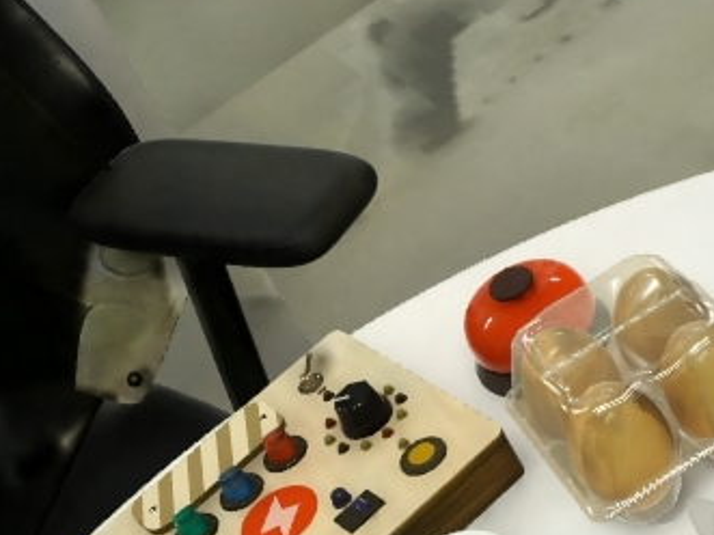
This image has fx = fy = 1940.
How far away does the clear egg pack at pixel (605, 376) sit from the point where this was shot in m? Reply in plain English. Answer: Close to 0.80 m.
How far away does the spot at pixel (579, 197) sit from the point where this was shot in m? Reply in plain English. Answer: Close to 2.34 m.
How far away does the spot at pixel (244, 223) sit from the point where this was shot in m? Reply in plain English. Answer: Close to 1.26 m.
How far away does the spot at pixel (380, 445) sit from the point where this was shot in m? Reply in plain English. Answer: Close to 0.90 m.
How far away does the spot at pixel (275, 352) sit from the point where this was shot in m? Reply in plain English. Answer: Close to 2.05 m.
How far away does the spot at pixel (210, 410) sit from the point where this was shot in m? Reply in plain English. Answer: Close to 1.52 m.
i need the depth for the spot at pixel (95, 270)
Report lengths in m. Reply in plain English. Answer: Its depth is about 1.44 m.
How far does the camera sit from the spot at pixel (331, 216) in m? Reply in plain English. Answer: Maybe 1.23 m.
